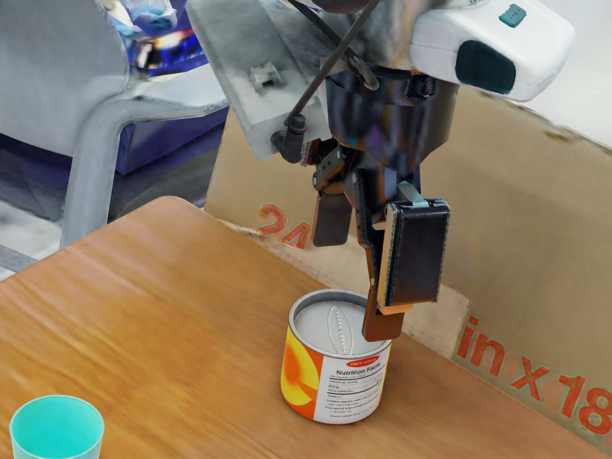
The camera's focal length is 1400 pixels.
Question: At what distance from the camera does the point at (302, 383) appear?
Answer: 33.4 in

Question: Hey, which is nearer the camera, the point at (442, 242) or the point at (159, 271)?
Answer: The point at (442, 242)

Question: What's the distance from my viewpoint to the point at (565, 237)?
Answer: 34.8 in

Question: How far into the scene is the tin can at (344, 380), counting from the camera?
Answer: 33.0 in

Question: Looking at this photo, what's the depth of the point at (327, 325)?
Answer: 33.8 in

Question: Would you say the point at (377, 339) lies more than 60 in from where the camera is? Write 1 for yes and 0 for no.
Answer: 0

